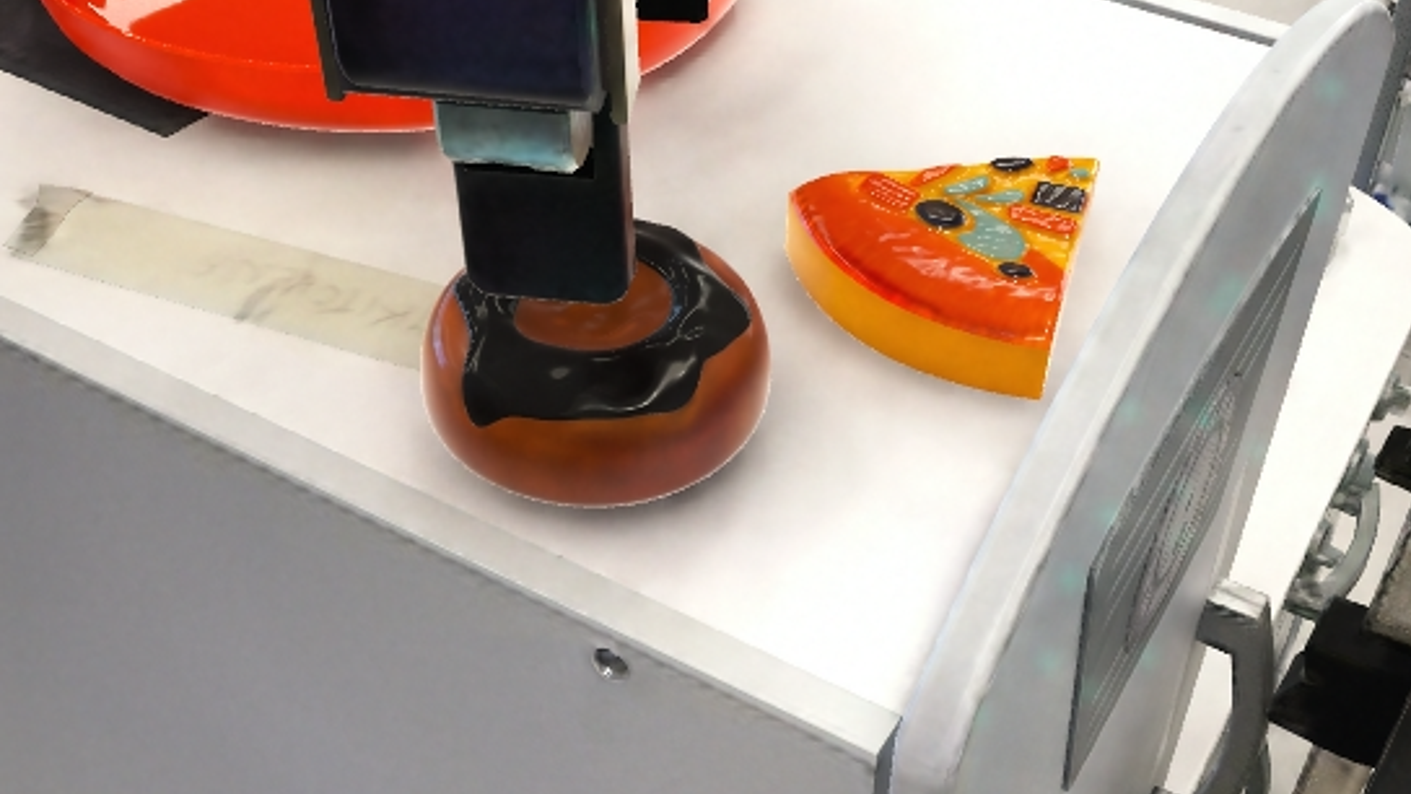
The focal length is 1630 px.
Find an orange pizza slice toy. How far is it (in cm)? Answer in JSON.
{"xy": [986, 245], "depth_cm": 31.0}
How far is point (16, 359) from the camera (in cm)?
30.1
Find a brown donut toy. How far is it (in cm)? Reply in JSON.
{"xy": [696, 390], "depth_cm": 26.7}
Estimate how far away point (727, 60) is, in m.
0.39
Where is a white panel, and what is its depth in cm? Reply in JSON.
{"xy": [1036, 707], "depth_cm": 27.6}
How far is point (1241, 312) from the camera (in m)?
0.32
